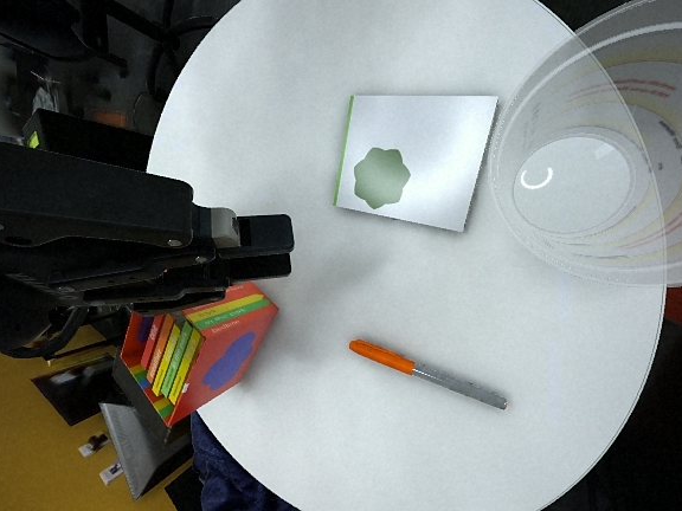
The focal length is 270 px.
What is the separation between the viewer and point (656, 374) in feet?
1.99

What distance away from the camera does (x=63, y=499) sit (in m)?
1.16

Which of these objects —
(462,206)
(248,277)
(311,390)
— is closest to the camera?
(248,277)

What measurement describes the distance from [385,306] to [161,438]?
128.0 centimetres

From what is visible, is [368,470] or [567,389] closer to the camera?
[567,389]

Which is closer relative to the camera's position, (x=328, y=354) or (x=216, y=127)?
(x=328, y=354)

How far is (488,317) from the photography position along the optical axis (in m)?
0.21

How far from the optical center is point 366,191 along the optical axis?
24.1 centimetres

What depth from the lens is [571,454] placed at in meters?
0.19

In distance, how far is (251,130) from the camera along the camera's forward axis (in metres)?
0.31

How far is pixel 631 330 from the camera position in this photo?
0.17m

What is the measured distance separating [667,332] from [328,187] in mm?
901

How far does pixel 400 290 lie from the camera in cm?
24.7

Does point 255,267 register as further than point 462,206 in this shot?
No

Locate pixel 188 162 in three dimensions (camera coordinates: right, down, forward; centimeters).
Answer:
(-20.2, -12.5, 37.6)

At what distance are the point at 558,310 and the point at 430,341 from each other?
98 millimetres

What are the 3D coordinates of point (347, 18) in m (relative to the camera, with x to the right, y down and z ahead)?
(0.007, -0.212, 0.243)

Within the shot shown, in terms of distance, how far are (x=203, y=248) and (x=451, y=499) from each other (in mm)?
303

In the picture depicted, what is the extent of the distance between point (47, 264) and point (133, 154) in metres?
1.69

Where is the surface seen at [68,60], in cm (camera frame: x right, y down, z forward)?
(-108.7, -78.1, 114.4)

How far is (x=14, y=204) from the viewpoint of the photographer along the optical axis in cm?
8.7

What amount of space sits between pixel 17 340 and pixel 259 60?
305 millimetres

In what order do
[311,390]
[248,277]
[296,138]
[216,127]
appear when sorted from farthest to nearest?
[216,127] > [311,390] > [296,138] > [248,277]
